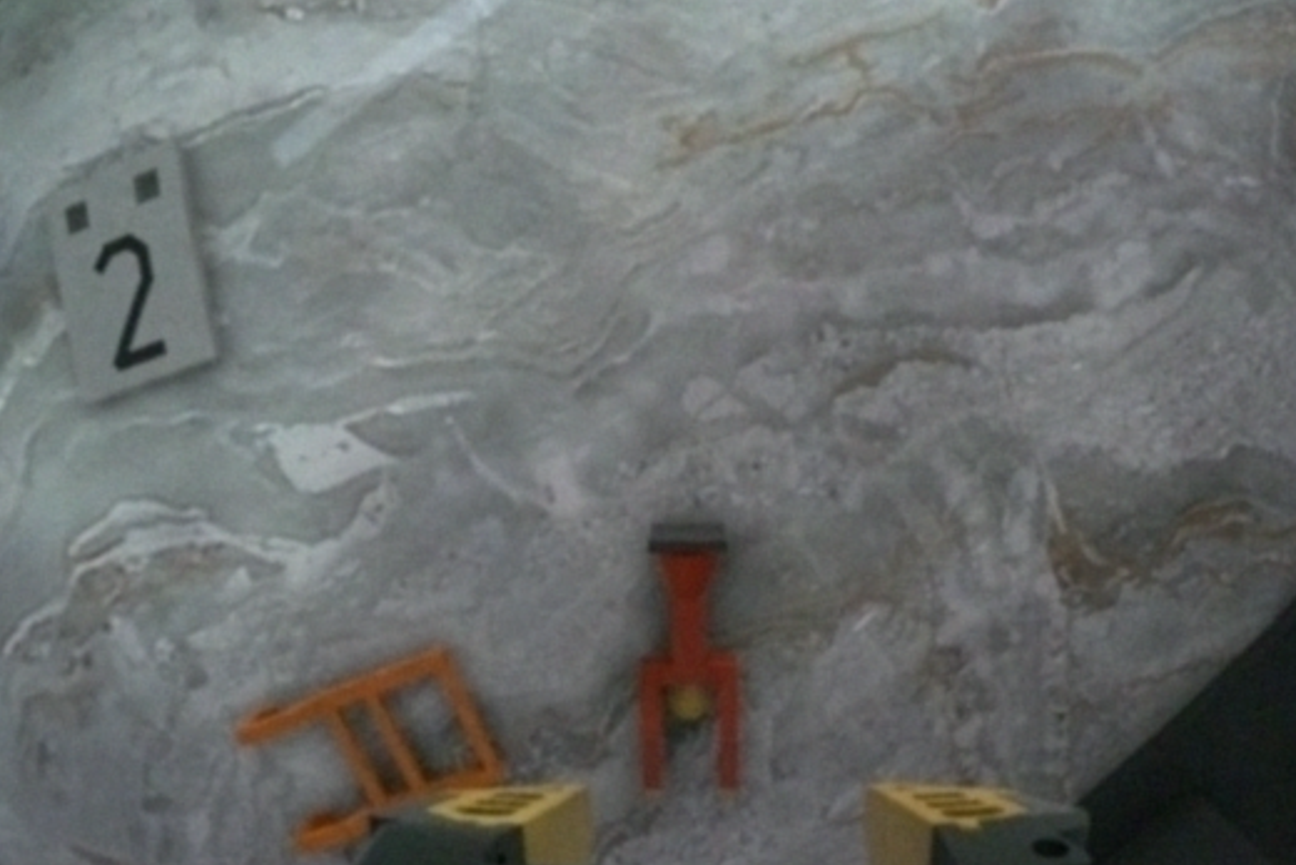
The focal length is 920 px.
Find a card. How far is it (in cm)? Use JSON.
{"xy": [155, 258], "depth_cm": 22.8}
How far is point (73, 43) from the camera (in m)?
0.222
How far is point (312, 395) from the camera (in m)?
0.241
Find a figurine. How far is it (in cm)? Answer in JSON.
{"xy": [699, 552], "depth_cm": 23.1}
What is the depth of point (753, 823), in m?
0.263
